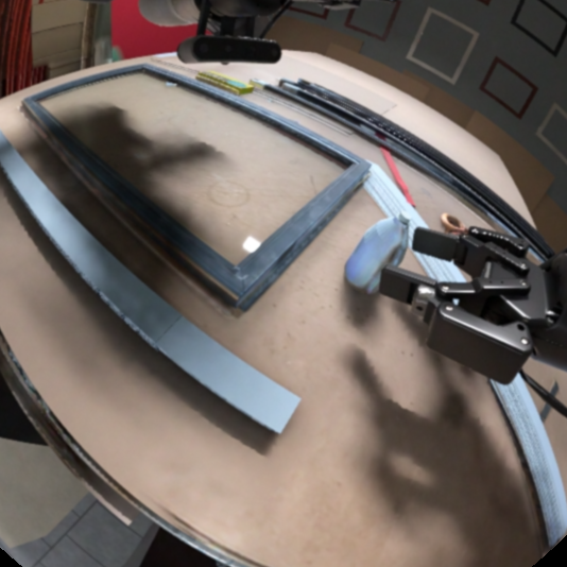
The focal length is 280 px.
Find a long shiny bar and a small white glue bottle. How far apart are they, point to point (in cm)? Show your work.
Long shiny bar: pixel (421, 170), depth ≈ 43.5 cm
Small white glue bottle: pixel (372, 245), depth ≈ 19.8 cm
Difference in the image plane ≈ 23.3 cm
Depth difference = 43.5 - 19.8 = 23.7 cm
Total distance = sqrt(difference in the image plane^2 + depth difference^2) = sqrt(23.3^2 + 23.7^2) = 33.2 cm
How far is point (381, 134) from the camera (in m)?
0.469
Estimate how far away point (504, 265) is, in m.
0.152
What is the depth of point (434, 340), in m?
0.130
